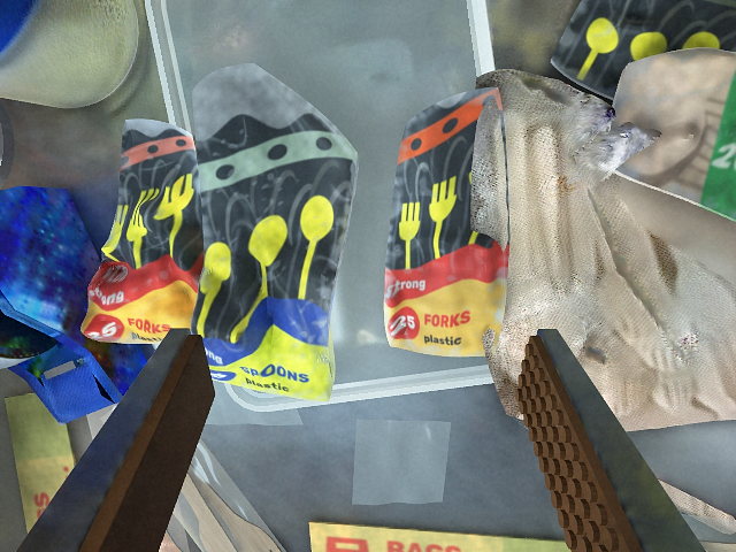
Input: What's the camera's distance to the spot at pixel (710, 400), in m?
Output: Roughly 0.294 m
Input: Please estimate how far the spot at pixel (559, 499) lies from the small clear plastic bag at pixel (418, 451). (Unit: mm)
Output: Roughly 244 mm
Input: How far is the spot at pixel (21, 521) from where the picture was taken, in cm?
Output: Roughly 36.7 cm
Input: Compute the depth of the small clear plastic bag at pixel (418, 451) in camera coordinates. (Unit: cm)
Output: Roughly 32.5 cm
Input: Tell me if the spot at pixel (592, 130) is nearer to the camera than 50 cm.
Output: Yes
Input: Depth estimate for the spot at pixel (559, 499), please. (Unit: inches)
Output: Roughly 3.7 in
